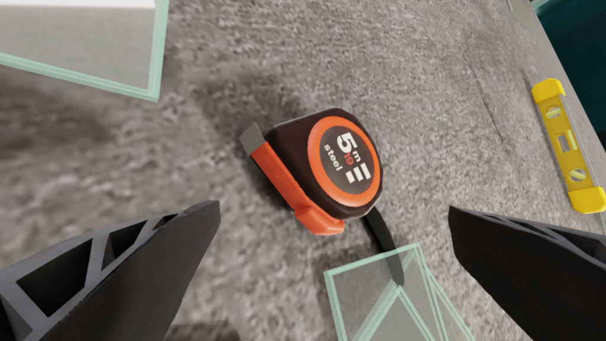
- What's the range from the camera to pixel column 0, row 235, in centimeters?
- Depth: 10.3 centimetres.
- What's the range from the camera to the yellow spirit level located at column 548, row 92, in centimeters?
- Depth: 51.5 centimetres.
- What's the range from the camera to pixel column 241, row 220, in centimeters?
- Depth: 15.4 centimetres.
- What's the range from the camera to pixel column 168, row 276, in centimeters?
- Depth: 7.2 centimetres.
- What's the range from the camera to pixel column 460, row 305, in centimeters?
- Depth: 23.5 centimetres.
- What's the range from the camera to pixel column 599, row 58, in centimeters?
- Depth: 135.2 centimetres.
